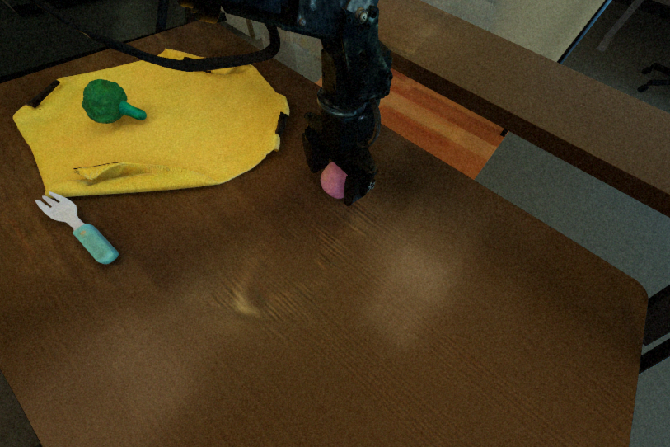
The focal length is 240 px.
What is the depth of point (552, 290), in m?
0.266
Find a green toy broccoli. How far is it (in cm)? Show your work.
Position in the image: (108, 104)
Opposite edges: (114, 81), (114, 122)
Span in the image = 122 − 81 = 41 px
Real span ≈ 4.8 cm
Distance from the camera = focal length × real span / span in the image = 240 × 4.8 / 41 = 28.1 cm
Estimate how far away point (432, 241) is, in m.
0.282
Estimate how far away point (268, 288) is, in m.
0.239
